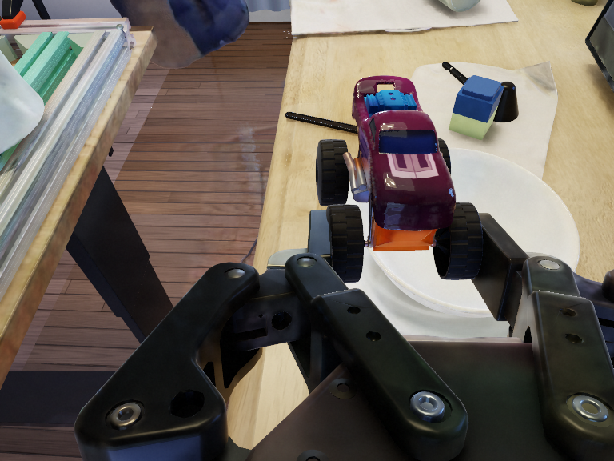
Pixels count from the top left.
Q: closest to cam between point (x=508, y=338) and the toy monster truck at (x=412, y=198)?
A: point (x=508, y=338)
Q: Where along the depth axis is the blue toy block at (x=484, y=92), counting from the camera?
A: roughly 15.2 in
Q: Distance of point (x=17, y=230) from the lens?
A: roughly 16.2 in
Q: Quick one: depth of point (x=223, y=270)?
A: roughly 4.6 in
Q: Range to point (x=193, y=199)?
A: roughly 65.4 in
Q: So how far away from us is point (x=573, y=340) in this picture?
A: roughly 3.4 in
